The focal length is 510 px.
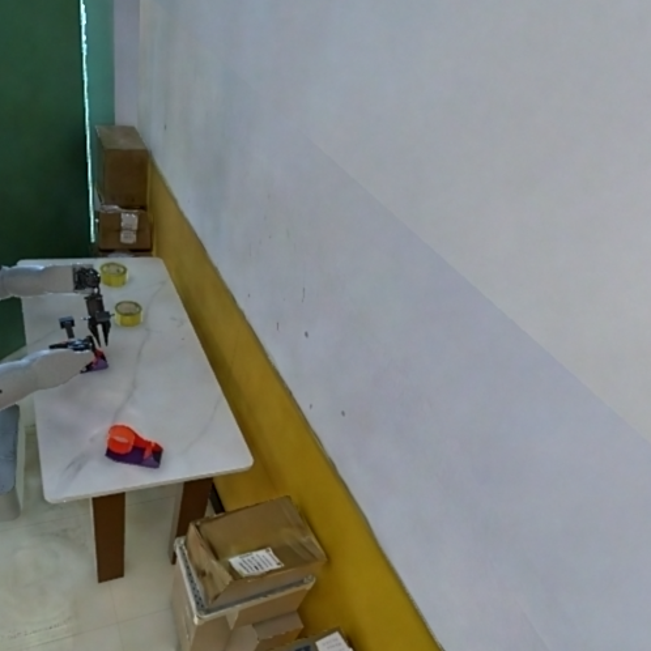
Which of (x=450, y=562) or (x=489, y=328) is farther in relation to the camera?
(x=450, y=562)

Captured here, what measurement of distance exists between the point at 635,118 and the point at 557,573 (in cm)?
59.3

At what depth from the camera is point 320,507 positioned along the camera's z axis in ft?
4.390

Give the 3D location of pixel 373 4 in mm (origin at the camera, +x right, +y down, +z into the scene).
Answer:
(58, -549, 1101)

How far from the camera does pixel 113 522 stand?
1.488 metres

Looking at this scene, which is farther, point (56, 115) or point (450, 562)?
point (56, 115)

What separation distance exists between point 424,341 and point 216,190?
3.633 feet

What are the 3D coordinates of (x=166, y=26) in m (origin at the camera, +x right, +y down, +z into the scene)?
(-0.646, -1.084, 2.134)

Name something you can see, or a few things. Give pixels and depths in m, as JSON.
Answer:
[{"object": "taped cardboard box", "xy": [251, 549], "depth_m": 1.265}]

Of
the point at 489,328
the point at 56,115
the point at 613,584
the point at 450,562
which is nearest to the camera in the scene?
the point at 613,584

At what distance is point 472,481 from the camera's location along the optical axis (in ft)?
2.966

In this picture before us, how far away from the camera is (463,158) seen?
3.032 ft

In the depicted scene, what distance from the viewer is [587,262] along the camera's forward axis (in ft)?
2.474

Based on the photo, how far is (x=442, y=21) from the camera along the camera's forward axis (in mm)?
960

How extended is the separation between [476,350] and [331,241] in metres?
0.477

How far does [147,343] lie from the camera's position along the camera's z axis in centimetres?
177.3

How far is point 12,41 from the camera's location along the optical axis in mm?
2033

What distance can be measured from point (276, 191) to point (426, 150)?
56.0 cm
